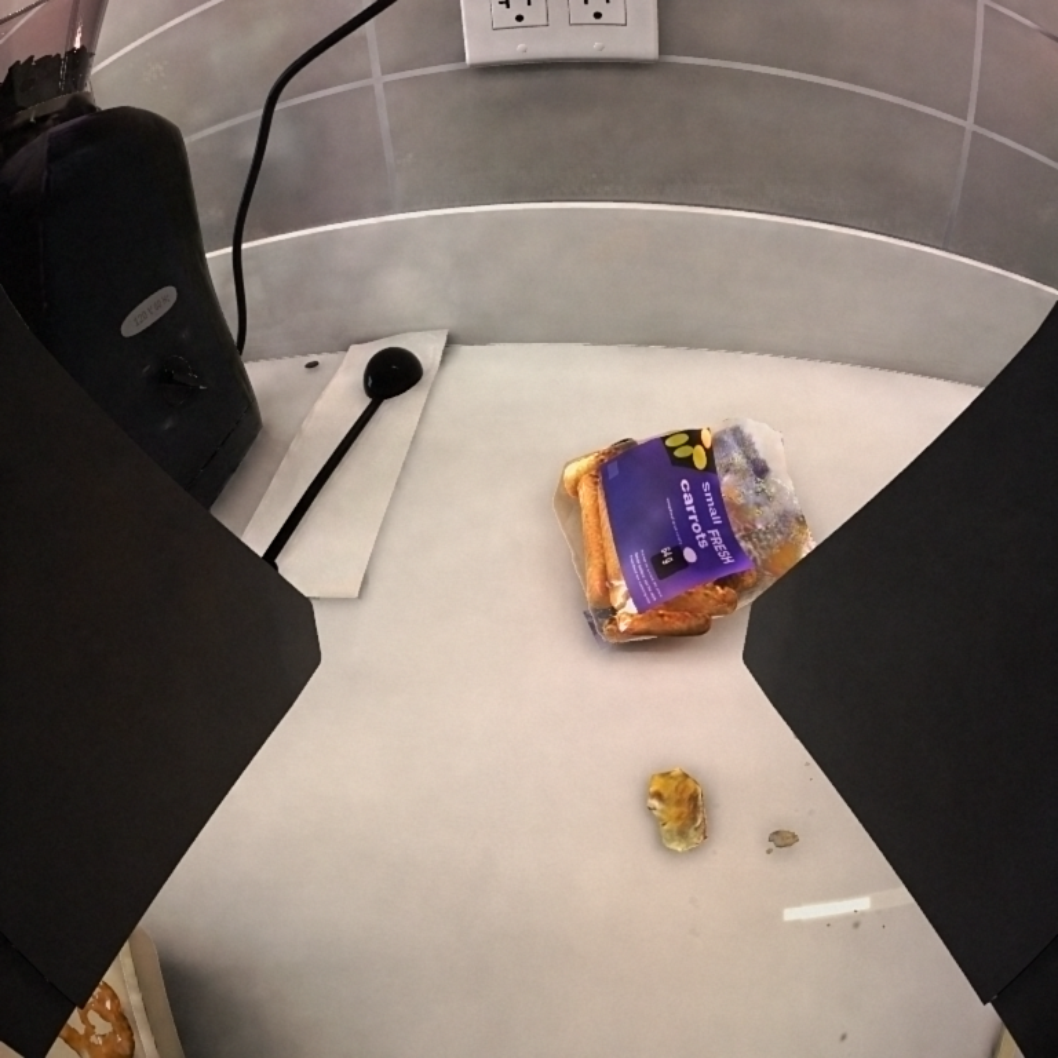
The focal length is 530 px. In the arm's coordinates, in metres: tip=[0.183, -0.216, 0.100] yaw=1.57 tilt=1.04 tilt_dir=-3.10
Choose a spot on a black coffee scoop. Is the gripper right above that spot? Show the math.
Black coffee scoop: at (393, 375)
Going straight down, the gripper lands at: (551, 797)
Error right in the image ≈ -0.095 m
Error up in the image ≈ 0.251 m
Image right, in the arm's axes = (cos(yaw), sin(yaw)) = (cos(1.57), sin(1.57)) = (0.001, 1.000)
Image up, in the arm's axes = (-sin(yaw), cos(yaw)) = (-1.000, 0.001)
Move = error right × image right + error up × image up = -0.095 × (0.001, 1.000) + 0.251 × (-1.000, 0.001) = (-0.251, -0.095) m
Goal = tip + move = (0.183, -0.216) + (-0.251, -0.095) = (-0.068, -0.311) m
Distance to move = √((-0.251)² + (-0.095)²) = 0.268 m
Lined up (within 0.02 m)? 0.268 ≥ 0.02, so no
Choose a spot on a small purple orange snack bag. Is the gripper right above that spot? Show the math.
Small purple orange snack bag: at (661, 562)
Going straight down, the gripper lands at: (551, 797)
Error right in the image ≈ 0.041 m
Error up in the image ≈ 0.070 m
Image right, in the arm's axes = (cos(yaw), sin(yaw)) = (cos(1.57), sin(1.57)) = (0.001, 1.000)
Image up, in the arm's axes = (-sin(yaw), cos(yaw)) = (-1.000, 0.001)
Move = error right × image right + error up × image up = 0.041 × (0.001, 1.000) + 0.070 × (-1.000, 0.001) = (-0.070, 0.041) m
Goal = tip + move = (0.183, -0.216) + (-0.070, 0.041) = (0.113, -0.175) m
Distance to move = √((-0.070)² + 0.041²) = 0.081 m
Lined up (within 0.02 m)? 0.081 ≥ 0.02, so no
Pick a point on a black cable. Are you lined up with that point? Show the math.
Black cable: at (250, 183)
Going straight down, the gripper lands at: (551, 797)
Error right in the image ≈ -0.165 m
Error up in the image ≈ 0.270 m
Image right, in the arm's axes = (cos(yaw), sin(yaw)) = (cos(1.57), sin(1.57)) = (0.001, 1.000)
Image up, in the arm's axes = (-sin(yaw), cos(yaw)) = (-1.000, 0.001)
Move = error right × image right + error up × image up = -0.165 × (0.001, 1.000) + 0.270 × (-1.000, 0.001) = (-0.270, -0.165) m
Goal = tip + move = (0.183, -0.216) + (-0.270, -0.165) = (-0.087, -0.381) m
Distance to move = √((-0.270)² + (-0.165)²) = 0.316 m
Lined up (within 0.02 m)? 0.316 ≥ 0.02, so no
